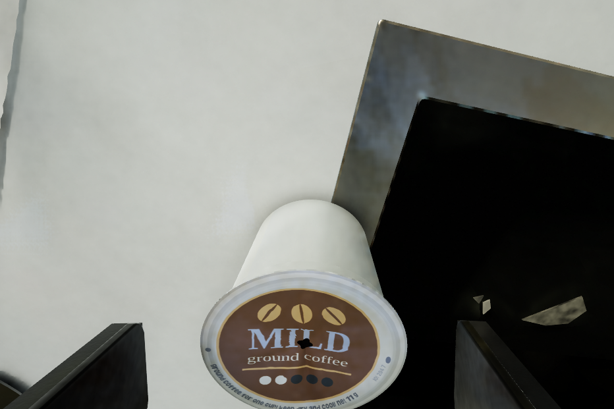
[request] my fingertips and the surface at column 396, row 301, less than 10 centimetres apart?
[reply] No
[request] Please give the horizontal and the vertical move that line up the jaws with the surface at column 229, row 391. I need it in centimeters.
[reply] 2.0 centimetres to the left; 1.7 centimetres down
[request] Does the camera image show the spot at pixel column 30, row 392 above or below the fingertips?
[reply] Below
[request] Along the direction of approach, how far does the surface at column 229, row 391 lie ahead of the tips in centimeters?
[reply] 0.9 centimetres
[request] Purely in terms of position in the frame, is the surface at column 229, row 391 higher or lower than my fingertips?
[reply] Lower
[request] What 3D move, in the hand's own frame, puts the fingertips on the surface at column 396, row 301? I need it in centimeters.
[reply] 6.2 centimetres to the right; 9.6 centimetres down; 26.6 centimetres forward
